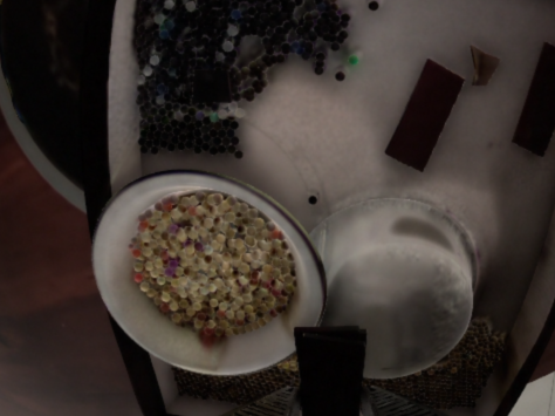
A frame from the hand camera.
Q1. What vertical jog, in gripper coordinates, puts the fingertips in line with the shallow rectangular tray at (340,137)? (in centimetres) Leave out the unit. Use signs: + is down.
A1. -11

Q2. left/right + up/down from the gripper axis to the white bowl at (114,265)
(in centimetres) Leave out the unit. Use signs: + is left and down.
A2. (11, -5)

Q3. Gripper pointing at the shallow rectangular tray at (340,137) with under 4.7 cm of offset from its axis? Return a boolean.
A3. false

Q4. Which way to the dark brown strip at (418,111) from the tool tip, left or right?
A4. right

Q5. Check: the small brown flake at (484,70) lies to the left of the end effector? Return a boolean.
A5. false

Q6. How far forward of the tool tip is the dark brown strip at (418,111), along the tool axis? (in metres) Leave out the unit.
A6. 0.03

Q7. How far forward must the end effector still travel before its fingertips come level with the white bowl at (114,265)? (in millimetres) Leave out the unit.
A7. 20

